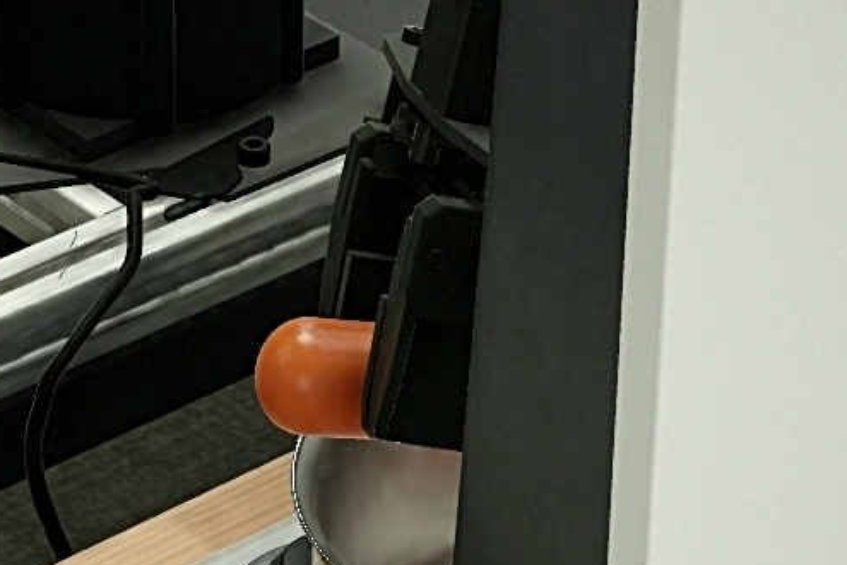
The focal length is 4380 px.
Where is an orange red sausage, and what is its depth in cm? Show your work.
Position in the image: (315, 379)
Edge pixels: (310, 436), (316, 317)
Apparent span = √((316 − 310)² + (436 − 317)²) = 119 px
True span ≈ 2.4 cm
Depth = focal length × true span ÷ apparent span = 4380 × 2.4 ÷ 119 = 88.3 cm
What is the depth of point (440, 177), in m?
0.877
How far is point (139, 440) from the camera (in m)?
2.145
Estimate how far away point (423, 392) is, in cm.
85.4
